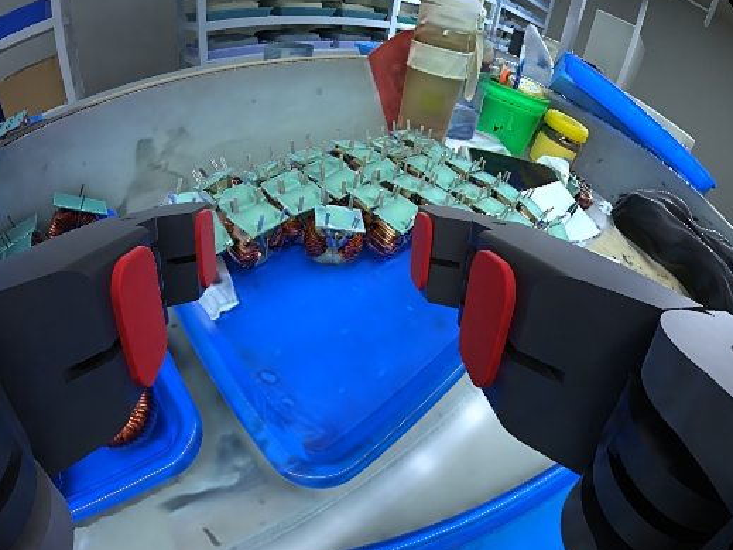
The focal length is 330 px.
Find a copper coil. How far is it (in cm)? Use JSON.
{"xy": [341, 232], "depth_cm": 22.8}
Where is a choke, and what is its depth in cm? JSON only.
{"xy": [260, 241], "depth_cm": 21.6}
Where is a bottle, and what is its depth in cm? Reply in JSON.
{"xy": [432, 77], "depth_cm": 32.1}
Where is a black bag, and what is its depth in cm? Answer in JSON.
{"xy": [682, 245], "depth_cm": 25.8}
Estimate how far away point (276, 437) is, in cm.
14.2
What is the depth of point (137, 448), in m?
0.143
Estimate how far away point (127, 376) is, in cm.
6.3
